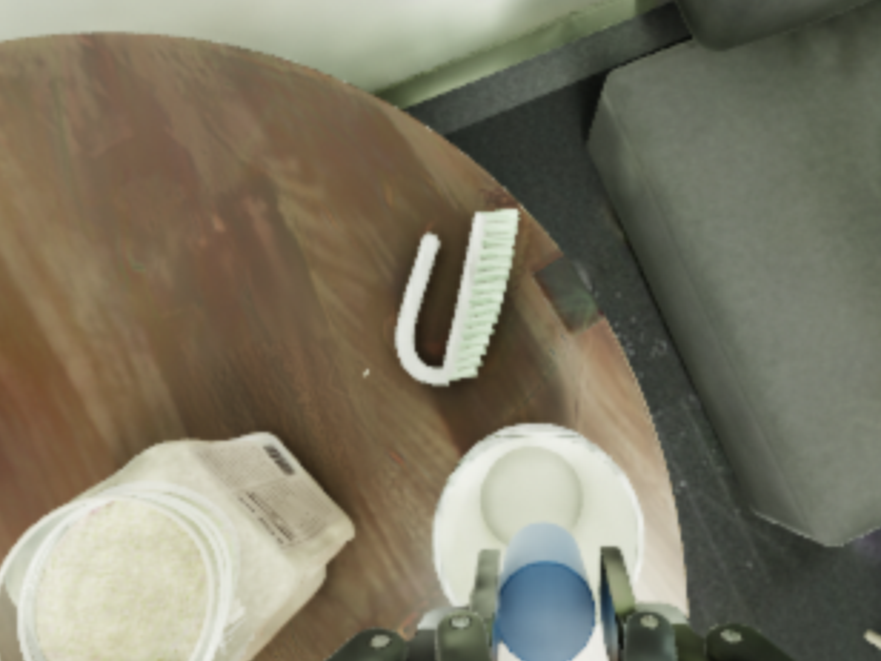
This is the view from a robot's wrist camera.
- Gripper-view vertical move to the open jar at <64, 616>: down
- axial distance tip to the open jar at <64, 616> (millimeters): 67
